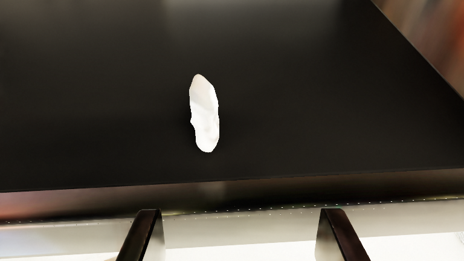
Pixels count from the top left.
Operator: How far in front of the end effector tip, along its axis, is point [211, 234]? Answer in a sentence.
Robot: In the pointing direction, the distance still to close between the jaws and point [211, 234] is 6.4 cm.
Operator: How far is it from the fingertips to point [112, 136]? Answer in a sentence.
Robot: The Euclidean distance from the gripper fingertips to point [112, 136] is 14.3 cm.
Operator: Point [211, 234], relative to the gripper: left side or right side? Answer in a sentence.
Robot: Point [211, 234] is positioned to the gripper's left.
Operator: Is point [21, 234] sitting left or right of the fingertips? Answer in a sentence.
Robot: Measured against the claw, point [21, 234] lies left.
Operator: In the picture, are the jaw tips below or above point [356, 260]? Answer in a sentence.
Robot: In the picture, the jaw tips are above point [356, 260].
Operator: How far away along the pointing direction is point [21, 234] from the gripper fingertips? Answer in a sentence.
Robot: The remaining forward travel before the fingers are even with point [21, 234] is 5.3 cm.
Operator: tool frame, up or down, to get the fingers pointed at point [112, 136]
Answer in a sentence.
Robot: For pointing at point [112, 136], the required vertical shift in the gripper frame is down.
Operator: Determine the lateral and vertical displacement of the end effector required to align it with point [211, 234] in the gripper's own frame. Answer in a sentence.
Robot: The in-plane displacement from the gripper axis to point [211, 234] amounts to 1.6 cm left and 6.5 cm down.
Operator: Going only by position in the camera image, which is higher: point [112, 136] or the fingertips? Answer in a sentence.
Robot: Point [112, 136] is higher in the camera image.
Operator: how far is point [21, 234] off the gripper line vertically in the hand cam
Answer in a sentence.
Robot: Seen from the wrist camera, point [21, 234] sits off the gripper axis vertically, at 5.5 cm down.
